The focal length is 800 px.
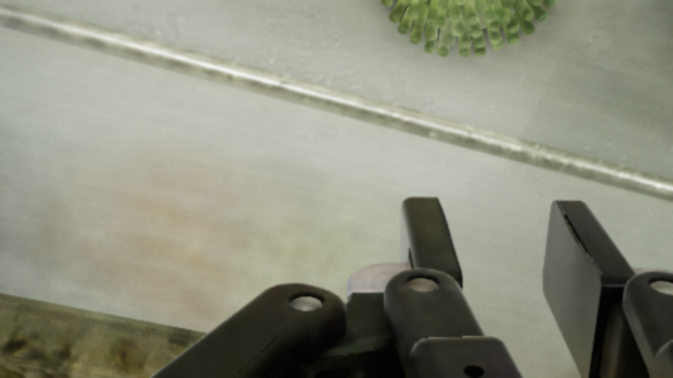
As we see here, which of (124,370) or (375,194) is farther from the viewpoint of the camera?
(375,194)

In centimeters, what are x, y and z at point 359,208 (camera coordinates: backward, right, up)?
(-30.9, 0.9, -0.7)

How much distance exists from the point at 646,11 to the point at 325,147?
0.14 m

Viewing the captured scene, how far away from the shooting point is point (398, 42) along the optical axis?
0.34 meters

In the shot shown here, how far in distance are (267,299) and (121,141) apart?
0.627 ft

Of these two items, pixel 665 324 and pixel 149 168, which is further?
pixel 149 168

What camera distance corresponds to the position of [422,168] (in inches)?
13.38

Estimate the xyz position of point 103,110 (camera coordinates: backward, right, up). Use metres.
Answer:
(-0.302, -0.088, 0.030)

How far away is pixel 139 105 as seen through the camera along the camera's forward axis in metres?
0.31

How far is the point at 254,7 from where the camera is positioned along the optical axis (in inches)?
12.75

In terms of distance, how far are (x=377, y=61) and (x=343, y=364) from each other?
239 millimetres

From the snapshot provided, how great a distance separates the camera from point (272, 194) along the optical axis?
299 millimetres

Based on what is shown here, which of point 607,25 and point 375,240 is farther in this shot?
point 607,25

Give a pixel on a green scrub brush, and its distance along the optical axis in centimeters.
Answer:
(454, 24), 30.1 centimeters

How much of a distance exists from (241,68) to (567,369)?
178mm

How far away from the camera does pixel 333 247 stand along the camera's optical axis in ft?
0.95

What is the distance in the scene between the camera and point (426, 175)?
0.34 m

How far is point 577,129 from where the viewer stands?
0.36 metres
